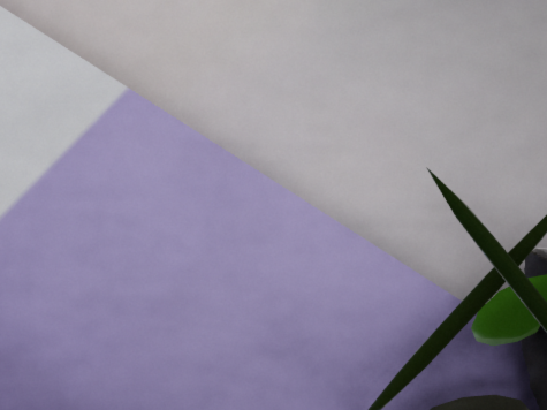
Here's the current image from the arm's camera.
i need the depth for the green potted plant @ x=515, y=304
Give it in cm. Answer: 10.4 centimetres
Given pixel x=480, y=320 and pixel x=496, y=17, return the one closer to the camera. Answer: pixel x=480, y=320
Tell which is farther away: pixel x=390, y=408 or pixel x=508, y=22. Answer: pixel x=508, y=22
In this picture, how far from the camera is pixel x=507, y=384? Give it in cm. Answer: 11.5 centimetres
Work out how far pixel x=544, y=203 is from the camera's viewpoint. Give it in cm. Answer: 13.4 centimetres
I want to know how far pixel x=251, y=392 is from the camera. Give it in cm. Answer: 11.2 centimetres
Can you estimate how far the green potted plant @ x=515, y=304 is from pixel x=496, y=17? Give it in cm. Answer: 7.0 centimetres
